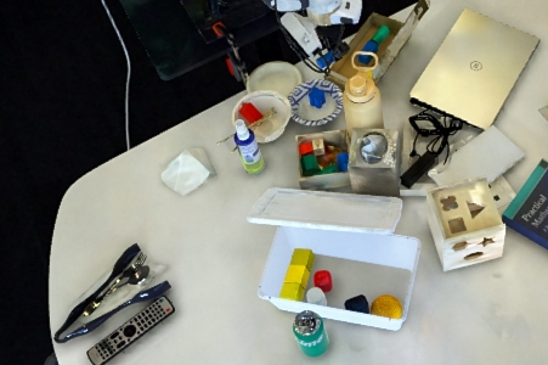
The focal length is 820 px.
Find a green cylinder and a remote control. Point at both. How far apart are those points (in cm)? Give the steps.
Green cylinder: pixel (316, 332), depth ≈ 169.1 cm
Remote control: pixel (156, 316), depth ≈ 184.2 cm
Gap across the image ≈ 36.7 cm
Depth gap = 184.2 - 169.1 = 15.1 cm
Distance = sqrt(gap across the image^2 + depth gap^2) = sqrt(36.7^2 + 15.1^2) = 39.7 cm
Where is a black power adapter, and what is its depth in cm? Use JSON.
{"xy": [413, 170], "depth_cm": 197.2}
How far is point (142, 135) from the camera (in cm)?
312.7
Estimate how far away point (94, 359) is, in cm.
179.2
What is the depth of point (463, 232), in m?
1.781
